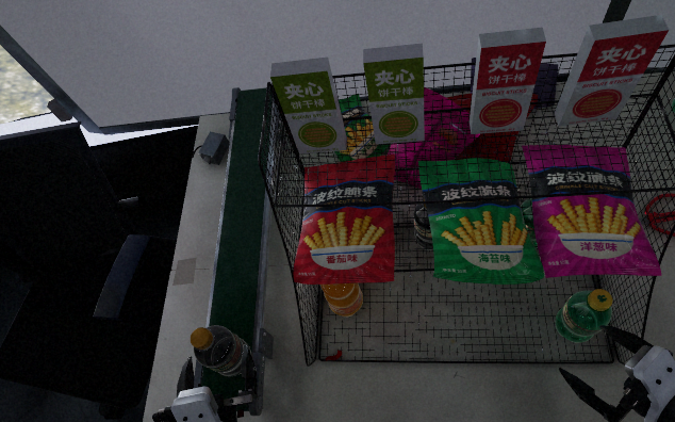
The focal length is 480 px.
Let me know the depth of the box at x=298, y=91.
54 cm.

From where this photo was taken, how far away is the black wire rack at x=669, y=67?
58 cm.

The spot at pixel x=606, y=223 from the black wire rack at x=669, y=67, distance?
20 cm.

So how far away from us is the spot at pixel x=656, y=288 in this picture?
82 cm.

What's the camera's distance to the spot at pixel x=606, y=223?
63 cm.

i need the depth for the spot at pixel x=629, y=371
56 cm.

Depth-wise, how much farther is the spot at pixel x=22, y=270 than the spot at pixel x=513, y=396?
62 cm.

